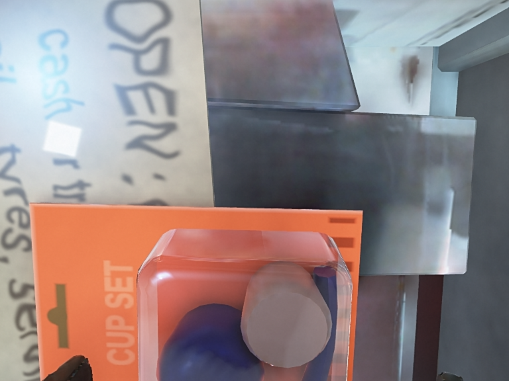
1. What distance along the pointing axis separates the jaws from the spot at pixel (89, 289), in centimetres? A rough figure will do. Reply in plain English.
Roughly 3 cm ahead of the tips.
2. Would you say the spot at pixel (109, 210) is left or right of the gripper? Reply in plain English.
Going by the photo, left.
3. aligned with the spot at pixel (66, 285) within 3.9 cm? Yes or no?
No.
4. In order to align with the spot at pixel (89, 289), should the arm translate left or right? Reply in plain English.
It's left for the spot at pixel (89, 289).
